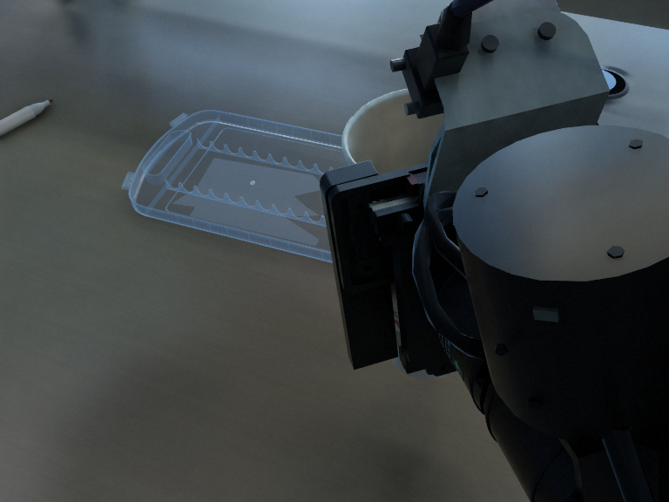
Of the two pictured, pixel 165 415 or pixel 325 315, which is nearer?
pixel 165 415

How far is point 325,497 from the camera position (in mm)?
427

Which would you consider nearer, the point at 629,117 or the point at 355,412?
the point at 355,412

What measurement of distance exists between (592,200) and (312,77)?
2.000 feet

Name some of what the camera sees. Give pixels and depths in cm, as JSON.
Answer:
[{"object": "white marker", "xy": [4, 125], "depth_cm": 67.7}]

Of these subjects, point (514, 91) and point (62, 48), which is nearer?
point (514, 91)

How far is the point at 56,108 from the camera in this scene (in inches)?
27.92

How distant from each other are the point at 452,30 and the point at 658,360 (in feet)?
0.353

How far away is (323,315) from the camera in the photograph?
1.710ft

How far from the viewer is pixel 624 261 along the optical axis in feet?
0.465

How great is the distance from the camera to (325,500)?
425 millimetres

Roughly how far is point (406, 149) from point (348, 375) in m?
0.186

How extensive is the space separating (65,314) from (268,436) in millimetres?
189

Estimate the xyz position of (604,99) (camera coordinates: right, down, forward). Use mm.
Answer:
(90, -50, 233)

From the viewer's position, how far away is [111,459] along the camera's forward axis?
1.465 ft

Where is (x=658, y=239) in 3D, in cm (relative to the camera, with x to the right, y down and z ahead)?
(6.6, -0.2, 14.4)

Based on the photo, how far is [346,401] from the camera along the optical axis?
47.2cm

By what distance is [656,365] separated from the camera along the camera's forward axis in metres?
0.159
